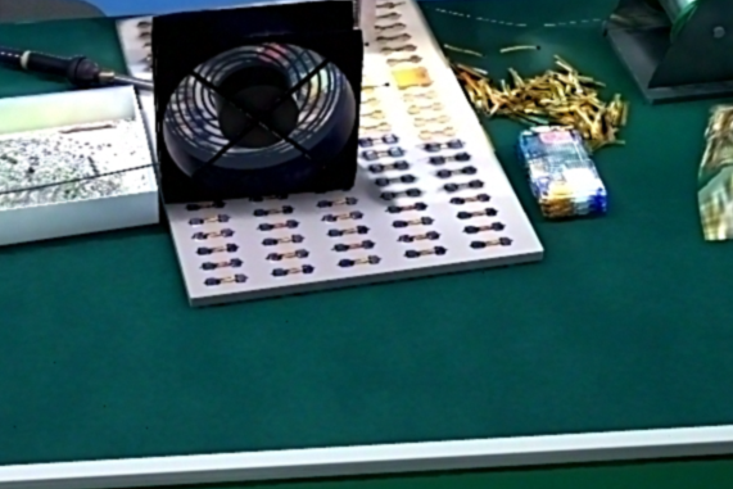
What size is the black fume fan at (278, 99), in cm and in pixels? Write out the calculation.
Real size ≈ 14.0 cm
Edge pixels: (154, 110), (360, 92)
Size in the image = √((360 − 154)² + (110 − 92)²) = 207 px
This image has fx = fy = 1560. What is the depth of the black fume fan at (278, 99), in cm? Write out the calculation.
Distance from the camera = focal length × real size ÷ size in the image = 1560 × 14.0 ÷ 207 = 105.5 cm
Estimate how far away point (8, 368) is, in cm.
100.5
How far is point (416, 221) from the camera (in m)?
1.084
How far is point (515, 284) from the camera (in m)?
1.043
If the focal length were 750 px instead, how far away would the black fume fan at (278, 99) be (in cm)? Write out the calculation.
Distance from the camera = focal length × real size ÷ size in the image = 750 × 14.0 ÷ 207 = 50.7 cm
